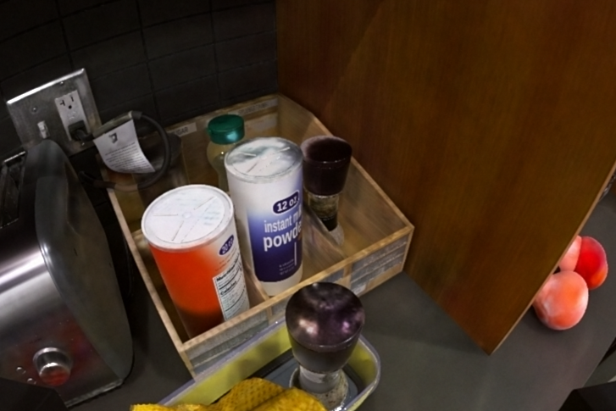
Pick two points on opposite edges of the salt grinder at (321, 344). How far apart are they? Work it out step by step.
Real size ≈ 5.1 cm
Edges: (288, 336), (352, 352)
Size in the image = √((352 − 288)² + (352 − 336)²) = 66 px
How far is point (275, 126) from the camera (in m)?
0.607
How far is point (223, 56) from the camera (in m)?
0.498
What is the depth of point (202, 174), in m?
0.584
